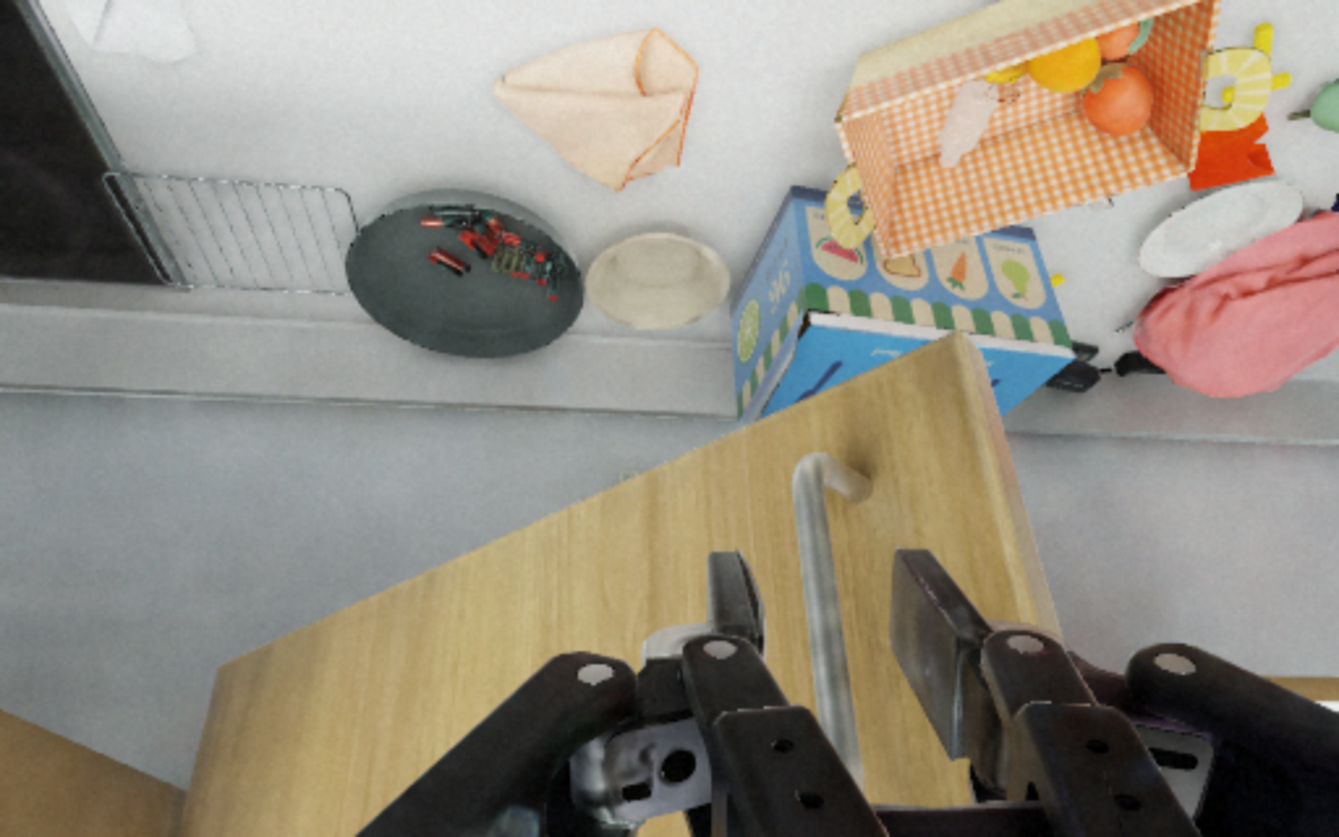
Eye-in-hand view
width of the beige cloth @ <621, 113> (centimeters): 15.5
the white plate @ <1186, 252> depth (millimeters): 935
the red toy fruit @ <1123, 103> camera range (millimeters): 697
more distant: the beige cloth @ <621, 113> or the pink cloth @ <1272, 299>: pink cloth
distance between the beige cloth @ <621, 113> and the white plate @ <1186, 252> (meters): 0.657
